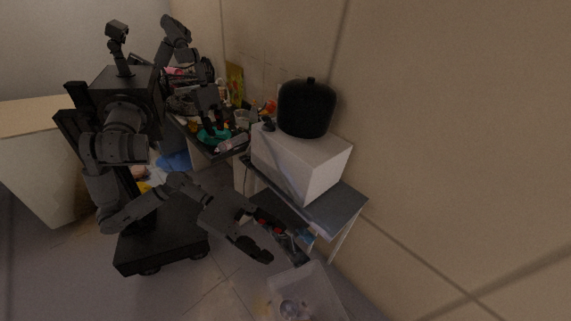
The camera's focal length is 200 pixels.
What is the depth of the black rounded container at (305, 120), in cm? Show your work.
Real size ≈ 30.4 cm
Edge pixels: (296, 137), (313, 77)
Apparent size = √((313 − 296)² + (137 − 77)²) = 62 px
Depth = focal length × real size / apparent size = 200 × 30.4 / 62 = 98.1 cm
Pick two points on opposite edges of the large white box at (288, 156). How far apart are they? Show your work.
Real size ≈ 57.6 cm
Edge pixels: (250, 137), (338, 180)
Apparent size = √((338 − 250)² + (180 − 137)²) = 98 px
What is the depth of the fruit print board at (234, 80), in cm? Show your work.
Real size ≈ 34.5 cm
Edge pixels: (234, 63), (234, 104)
Apparent size = 104 − 63 = 41 px
Depth = focal length × real size / apparent size = 200 × 34.5 / 41 = 168.3 cm
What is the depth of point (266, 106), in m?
1.41
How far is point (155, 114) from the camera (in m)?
0.83
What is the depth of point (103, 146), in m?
0.56
